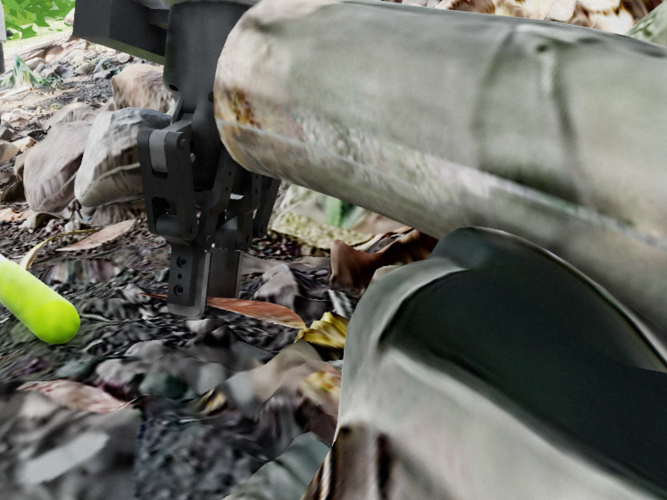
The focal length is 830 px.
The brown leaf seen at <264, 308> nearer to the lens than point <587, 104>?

no

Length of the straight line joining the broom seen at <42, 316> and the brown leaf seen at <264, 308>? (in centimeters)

14.0 cm

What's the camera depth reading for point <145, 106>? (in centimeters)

108.0 cm

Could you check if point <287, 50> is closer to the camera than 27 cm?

no

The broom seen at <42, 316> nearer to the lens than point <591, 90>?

no

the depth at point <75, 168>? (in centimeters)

100.7 cm

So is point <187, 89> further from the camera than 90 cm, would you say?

no

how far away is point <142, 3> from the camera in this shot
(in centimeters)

48.4 cm

